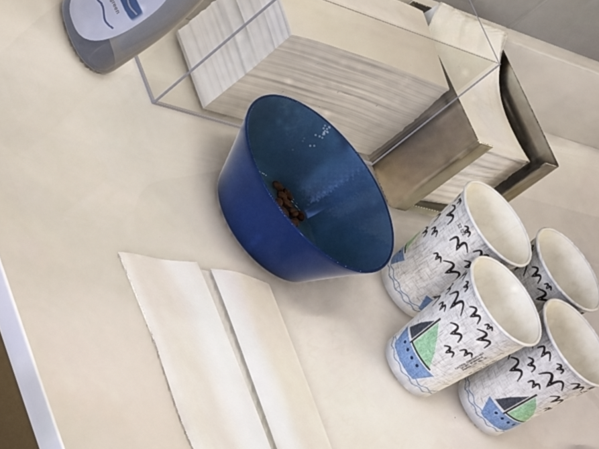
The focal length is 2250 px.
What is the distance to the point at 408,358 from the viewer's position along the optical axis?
190.8cm

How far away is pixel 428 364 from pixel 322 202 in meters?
0.171

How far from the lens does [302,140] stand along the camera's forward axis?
1.935 metres

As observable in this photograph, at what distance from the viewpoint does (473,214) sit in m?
2.008

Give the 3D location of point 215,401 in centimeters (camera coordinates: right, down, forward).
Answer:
(-6.3, 13.4, 169.3)

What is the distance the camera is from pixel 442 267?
77.01 inches

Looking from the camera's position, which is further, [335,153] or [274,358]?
[335,153]

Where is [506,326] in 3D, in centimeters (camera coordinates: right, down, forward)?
(17.8, 8.7, 193.3)

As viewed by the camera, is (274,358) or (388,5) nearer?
(274,358)

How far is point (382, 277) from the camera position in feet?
6.556

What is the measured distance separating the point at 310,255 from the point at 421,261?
0.604 feet

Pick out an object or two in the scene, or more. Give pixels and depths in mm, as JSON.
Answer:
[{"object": "blue bowl", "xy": [349, 247], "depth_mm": 1917}, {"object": "paper cup", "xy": [502, 322], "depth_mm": 1936}, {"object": "napkin holder", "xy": [419, 161], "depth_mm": 2073}, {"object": "white napkin", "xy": [251, 388], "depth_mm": 1743}, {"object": "dish soap bottle", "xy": [135, 7], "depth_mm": 1789}]

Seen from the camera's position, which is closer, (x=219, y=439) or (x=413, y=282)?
(x=219, y=439)

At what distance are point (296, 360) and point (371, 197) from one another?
7.64 inches

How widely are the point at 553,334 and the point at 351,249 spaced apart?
21.2 centimetres

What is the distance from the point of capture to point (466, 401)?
77.77 inches

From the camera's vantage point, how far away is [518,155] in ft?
7.010

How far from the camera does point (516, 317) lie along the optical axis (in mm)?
1930
